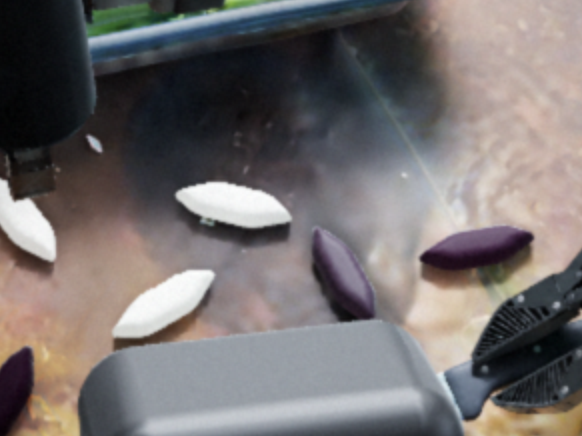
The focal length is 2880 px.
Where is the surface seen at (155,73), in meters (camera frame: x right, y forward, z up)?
(-0.091, 1.928, 0.097)

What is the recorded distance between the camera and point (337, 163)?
1903 millimetres

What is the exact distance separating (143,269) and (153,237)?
0.024m

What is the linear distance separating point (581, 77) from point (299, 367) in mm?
807

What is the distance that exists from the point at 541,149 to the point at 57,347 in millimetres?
348

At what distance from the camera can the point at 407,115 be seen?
192.1 centimetres

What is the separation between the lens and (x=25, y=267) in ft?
6.115

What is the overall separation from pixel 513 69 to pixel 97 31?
0.282 meters

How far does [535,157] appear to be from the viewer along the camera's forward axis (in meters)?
1.910

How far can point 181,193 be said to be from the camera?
1.876 metres

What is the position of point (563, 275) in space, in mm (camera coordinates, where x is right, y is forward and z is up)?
(168, 1779, -35)

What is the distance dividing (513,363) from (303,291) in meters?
0.152

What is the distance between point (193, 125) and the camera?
1.912 meters

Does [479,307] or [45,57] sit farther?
[479,307]

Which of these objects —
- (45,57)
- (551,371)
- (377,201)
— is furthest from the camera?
(377,201)

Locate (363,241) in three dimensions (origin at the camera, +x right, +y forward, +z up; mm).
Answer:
(47, 1880, -15)

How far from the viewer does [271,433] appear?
1127mm

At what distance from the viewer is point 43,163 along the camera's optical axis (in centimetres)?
167.5

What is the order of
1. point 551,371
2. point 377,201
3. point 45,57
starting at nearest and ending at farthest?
point 45,57
point 551,371
point 377,201

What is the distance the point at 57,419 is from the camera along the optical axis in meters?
1.820

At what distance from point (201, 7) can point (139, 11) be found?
27.2cm
